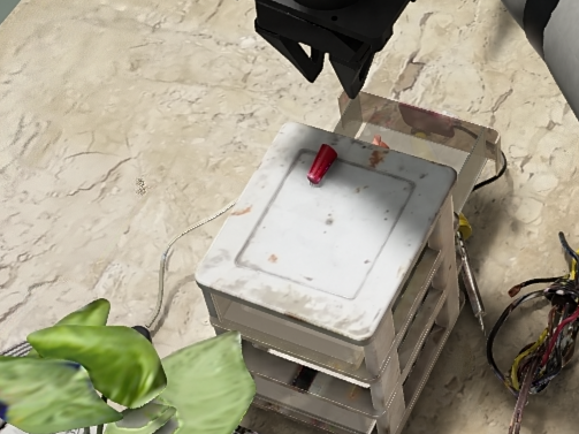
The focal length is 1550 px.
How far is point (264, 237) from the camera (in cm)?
100.0
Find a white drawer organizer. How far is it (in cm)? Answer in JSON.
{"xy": [359, 340], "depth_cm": 95.0}
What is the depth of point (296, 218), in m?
1.005
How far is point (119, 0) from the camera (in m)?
1.343
